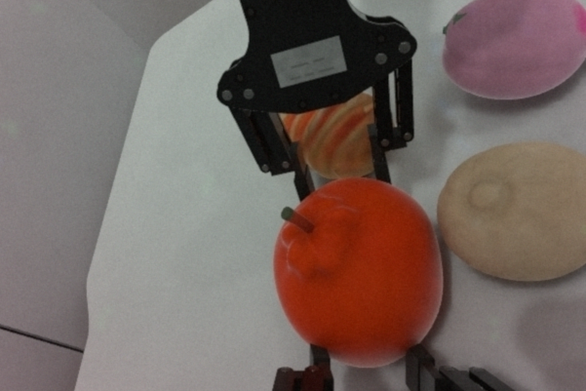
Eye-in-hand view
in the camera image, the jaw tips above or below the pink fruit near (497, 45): below
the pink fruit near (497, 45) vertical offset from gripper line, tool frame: up 6 inches
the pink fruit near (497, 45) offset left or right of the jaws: right 3 inches
